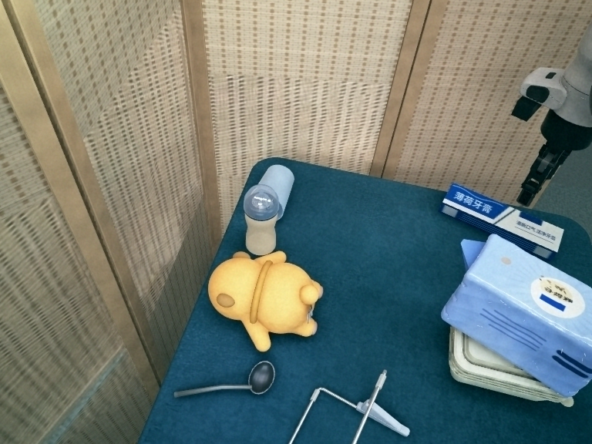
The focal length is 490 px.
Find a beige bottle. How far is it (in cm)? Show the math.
Location: (261, 206)
Opposite edges: (245, 219), (276, 219)
Span in the image = 276 − 245 = 31 px
Actual span ≈ 5.3 cm
Distance from the camera = focal length × actual span / span in the image = 490 × 5.3 / 31 = 83.8 cm
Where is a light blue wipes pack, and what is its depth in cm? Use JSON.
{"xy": [513, 304], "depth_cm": 62.0}
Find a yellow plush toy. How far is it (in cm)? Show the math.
Location: (286, 304)
Opposite edges: (229, 259), (308, 336)
Span in the image = √((308 − 229)² + (336 − 259)²) = 110 px
Actual span ≈ 17.2 cm
Distance from the camera = focal length × actual span / span in the image = 490 × 17.2 / 110 = 76.6 cm
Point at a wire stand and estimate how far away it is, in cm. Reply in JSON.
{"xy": [369, 408], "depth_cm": 57.0}
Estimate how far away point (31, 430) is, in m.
0.913
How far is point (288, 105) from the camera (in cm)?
107.6
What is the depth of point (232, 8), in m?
0.908
